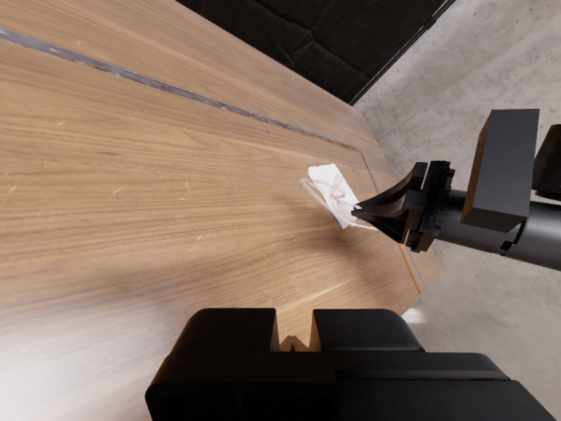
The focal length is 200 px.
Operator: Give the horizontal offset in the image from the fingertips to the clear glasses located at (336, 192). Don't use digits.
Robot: Right: three inches
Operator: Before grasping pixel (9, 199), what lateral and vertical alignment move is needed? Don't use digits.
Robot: Left: nine inches, up: three inches
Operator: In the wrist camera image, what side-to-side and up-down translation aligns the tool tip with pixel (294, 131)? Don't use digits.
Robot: Right: zero inches, up: six inches
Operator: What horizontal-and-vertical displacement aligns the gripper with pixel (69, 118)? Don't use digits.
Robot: Left: nine inches, up: six inches
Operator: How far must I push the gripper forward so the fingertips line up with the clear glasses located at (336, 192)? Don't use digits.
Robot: Seven inches
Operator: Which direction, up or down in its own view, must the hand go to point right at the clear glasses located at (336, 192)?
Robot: Up
